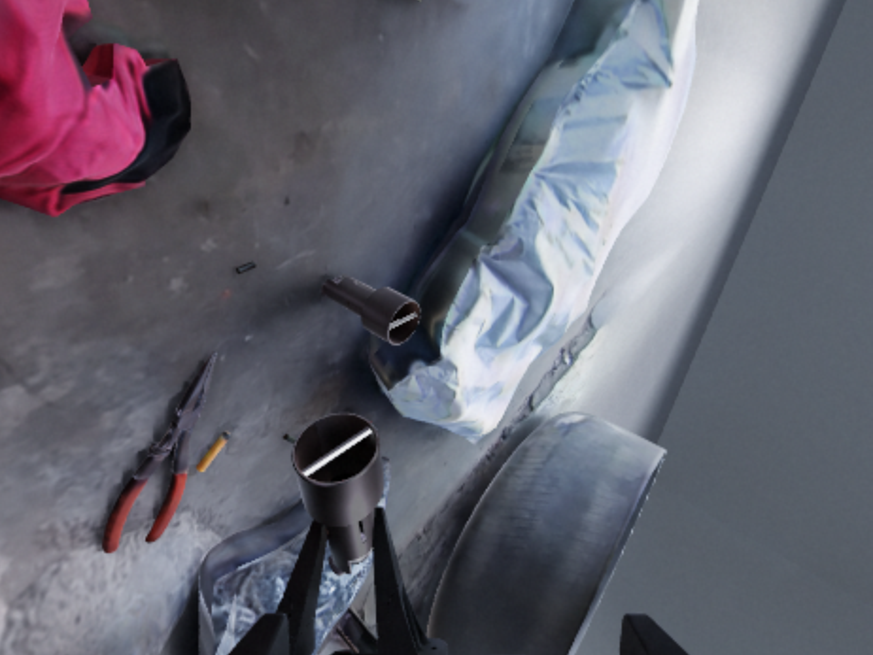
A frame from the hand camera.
What do the fingertips have to move, sideways, up/down and forward/back, to reach the spot at x=142, y=650? I need it in inches. Round it. -> left 9 inches / down 11 inches / forward 9 inches
The white sack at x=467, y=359, left of the hand or right of it? -> right
How far left or right of the fingertips is the red-handled needle-nose pliers at x=191, y=410? I need it in inches. Round it. -> left 8 inches
